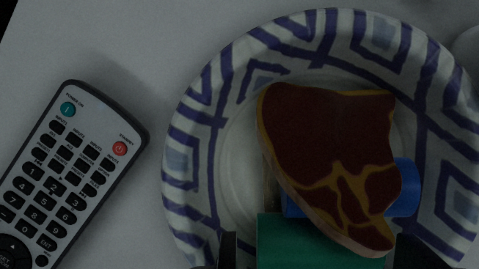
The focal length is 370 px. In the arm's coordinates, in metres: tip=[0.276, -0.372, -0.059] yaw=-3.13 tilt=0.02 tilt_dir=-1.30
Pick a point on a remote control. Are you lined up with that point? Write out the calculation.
Remote control: pixel (59, 159)
Spot straight below the gripper: (308, 238)
Offset right in the image ≈ -0.123 m
Offset up in the image ≈ 0.035 m
Image right, in the arm's axes = (cos(yaw), sin(yaw)) = (cos(-3.13), sin(-3.13)) = (-1.000, -0.012)
Image up, in the arm's axes = (-sin(yaw), cos(yaw)) = (0.012, -1.000)
Move = offset right × image right + offset up × image up = -0.123 × (-1.000, -0.012) + 0.035 × (0.012, -1.000) = (0.123, -0.034) m
Goal = tip + move = (0.276, -0.372) + (0.123, -0.034) = (0.399, -0.406) m
Distance to move = √(0.123² + (-0.034)²) = 0.128 m
Lined up (within 0.02 m)? 0.128 ≥ 0.02, so no
